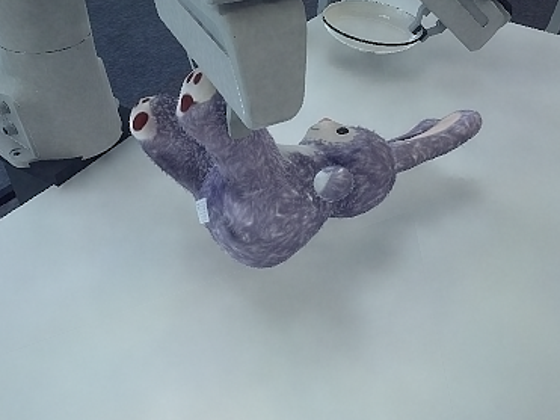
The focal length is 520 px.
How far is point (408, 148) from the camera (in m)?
0.57
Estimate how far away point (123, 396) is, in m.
0.46
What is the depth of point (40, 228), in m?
0.60
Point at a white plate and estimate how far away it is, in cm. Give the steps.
Location: (387, 30)
Edge pixels: (321, 19), (424, 36)
Size in the image = sqrt((424 - 321)^2 + (36 - 19)^2) = 104 px
True size ≈ 17.7 cm
Depth = focal length * true size / size in the image = 520 * 17.7 / 104 = 88.5 cm
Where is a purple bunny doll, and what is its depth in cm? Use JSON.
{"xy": [340, 171], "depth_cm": 42.8}
